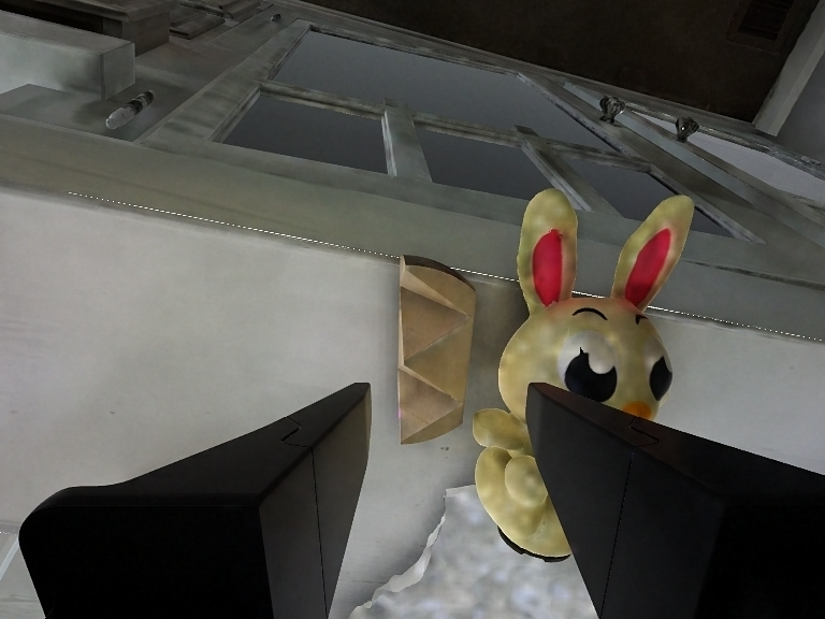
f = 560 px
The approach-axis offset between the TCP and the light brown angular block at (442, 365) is 47mm.
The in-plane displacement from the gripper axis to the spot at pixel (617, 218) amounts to 125mm right and 16mm down.
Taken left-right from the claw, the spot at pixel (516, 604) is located 47mm right.
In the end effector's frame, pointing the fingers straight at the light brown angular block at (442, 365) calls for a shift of 1mm right and 18mm down.
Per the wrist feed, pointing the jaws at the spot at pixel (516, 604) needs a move down.
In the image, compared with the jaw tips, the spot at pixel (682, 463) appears lower.
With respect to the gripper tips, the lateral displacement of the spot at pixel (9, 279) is 144mm left.
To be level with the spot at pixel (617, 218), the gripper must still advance 242mm.
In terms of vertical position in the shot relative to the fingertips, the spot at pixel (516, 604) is further down.
